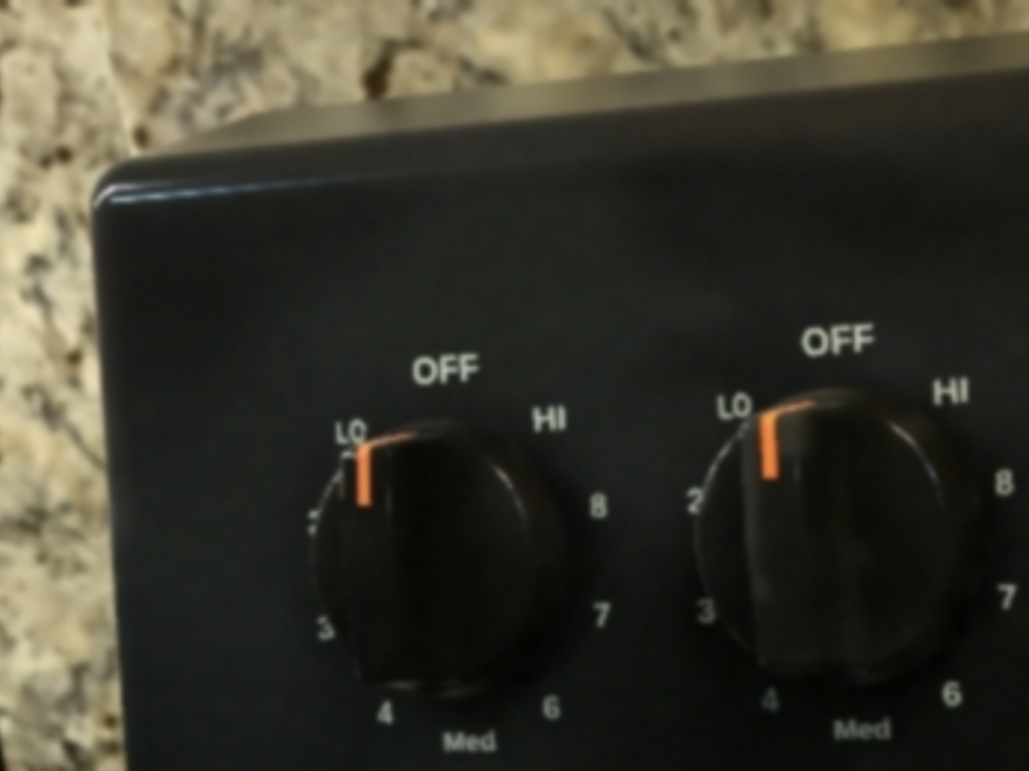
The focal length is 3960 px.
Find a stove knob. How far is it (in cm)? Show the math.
Location: (453, 568)
Edges: (439, 419), (439, 696)
Apparent span = 696 - 419 = 277 px
Real span ~ 4.7 cm
Distance = focal length * real span / apparent span = 3960 * 4.7 / 277 = 67.2 cm
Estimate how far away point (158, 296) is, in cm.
70.4
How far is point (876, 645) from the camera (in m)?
0.639
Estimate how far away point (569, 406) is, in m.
0.672
